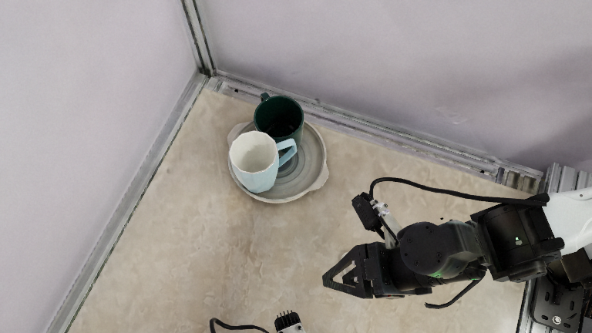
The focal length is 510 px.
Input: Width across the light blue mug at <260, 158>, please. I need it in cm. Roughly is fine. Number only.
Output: 9
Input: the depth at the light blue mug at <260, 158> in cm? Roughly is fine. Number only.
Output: 96
